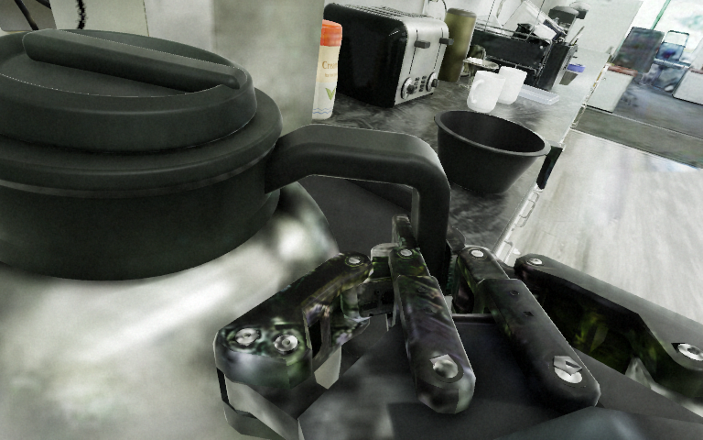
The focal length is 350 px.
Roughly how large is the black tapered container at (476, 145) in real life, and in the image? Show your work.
Actual size ≈ 19.1 cm
Edges: (437, 141), (551, 170)
Size in the image = √((551 − 437)² + (170 − 141)²) = 118 px
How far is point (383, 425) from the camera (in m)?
0.067
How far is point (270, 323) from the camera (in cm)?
9.0
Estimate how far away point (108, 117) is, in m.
0.086
